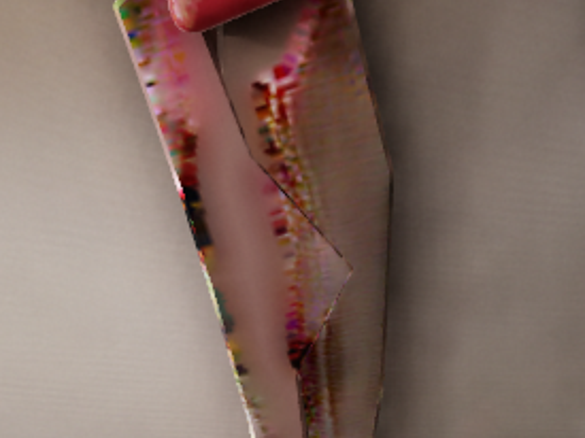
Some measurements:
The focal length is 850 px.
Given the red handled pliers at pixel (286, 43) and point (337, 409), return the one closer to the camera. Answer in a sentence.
The red handled pliers at pixel (286, 43) and point (337, 409) differ in depth, and the closer of them is the red handled pliers at pixel (286, 43).
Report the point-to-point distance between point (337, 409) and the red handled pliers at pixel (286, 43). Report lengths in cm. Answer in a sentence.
Measured in 3D, the distance from point (337, 409) to the red handled pliers at pixel (286, 43) is 6.0 centimeters.
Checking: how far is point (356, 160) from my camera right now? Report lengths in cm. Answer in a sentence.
Relative to the camera, point (356, 160) sits at a depth of 12.1 centimeters.
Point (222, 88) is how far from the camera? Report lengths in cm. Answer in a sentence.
The camera is separated from point (222, 88) by 11.5 centimeters.
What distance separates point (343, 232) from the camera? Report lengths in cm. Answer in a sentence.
The range from the camera to point (343, 232) is 12.5 centimeters.
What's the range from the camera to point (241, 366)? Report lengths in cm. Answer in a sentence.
The scene depth at point (241, 366) is 13.4 centimeters.
